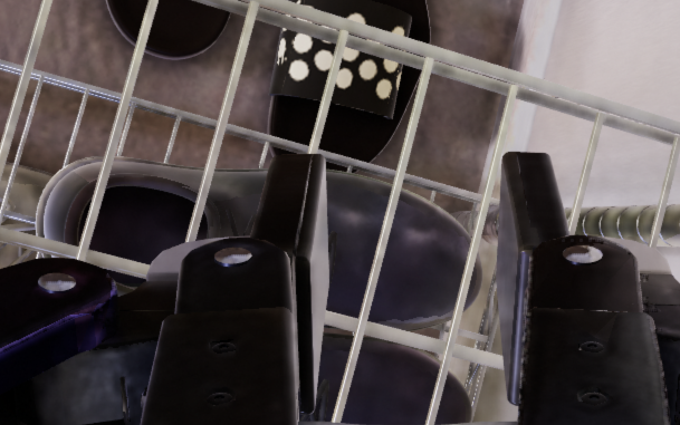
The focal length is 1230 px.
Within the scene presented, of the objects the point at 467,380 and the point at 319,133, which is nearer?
the point at 319,133

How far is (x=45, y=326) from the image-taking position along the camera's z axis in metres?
0.125

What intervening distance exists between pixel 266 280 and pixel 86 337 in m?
0.019

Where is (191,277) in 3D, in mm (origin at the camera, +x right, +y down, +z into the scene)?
(-16, 7, 132)

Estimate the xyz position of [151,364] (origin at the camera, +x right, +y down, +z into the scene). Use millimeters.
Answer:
(-20, 16, 132)

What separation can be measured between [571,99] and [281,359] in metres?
0.322

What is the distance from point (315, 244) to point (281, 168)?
0.067 ft

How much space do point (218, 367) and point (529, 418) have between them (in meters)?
0.027

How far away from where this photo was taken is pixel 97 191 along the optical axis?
380 mm

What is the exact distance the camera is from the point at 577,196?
41.1 centimetres

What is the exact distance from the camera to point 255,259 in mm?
136

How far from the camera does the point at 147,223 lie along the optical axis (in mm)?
784

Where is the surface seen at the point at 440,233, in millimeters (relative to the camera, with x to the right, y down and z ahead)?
(65, 14, 799)

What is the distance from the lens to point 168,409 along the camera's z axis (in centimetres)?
9.8

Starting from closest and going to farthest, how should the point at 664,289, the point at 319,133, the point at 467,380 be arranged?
the point at 664,289, the point at 319,133, the point at 467,380

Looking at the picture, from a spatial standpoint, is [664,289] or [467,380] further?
[467,380]

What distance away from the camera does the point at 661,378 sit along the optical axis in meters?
0.101

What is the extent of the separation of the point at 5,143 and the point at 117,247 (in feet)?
1.340

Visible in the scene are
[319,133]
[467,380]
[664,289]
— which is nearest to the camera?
[664,289]

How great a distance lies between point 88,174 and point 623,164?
32.7 cm

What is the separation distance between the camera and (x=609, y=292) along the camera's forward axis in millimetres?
126

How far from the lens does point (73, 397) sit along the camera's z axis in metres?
0.131
